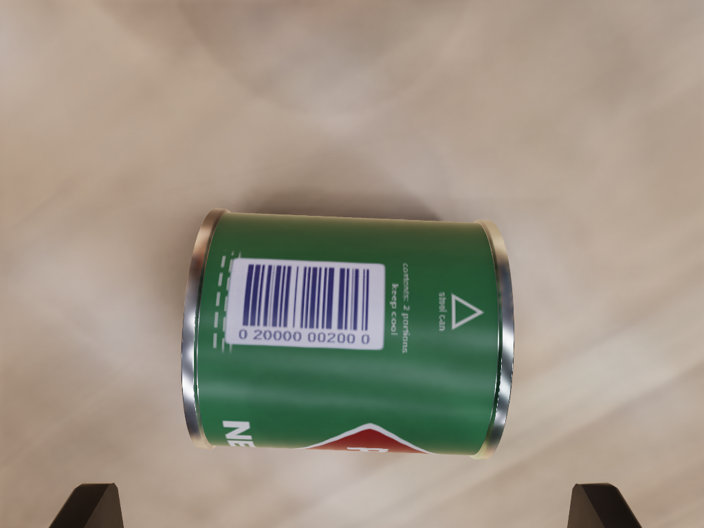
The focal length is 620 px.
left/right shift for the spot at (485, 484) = 5.1 cm to the right
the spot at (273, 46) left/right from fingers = 2.1 cm to the left
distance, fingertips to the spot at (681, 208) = 14.1 cm
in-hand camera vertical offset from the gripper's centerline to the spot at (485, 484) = 7.2 cm down
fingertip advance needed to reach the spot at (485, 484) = 8.9 cm
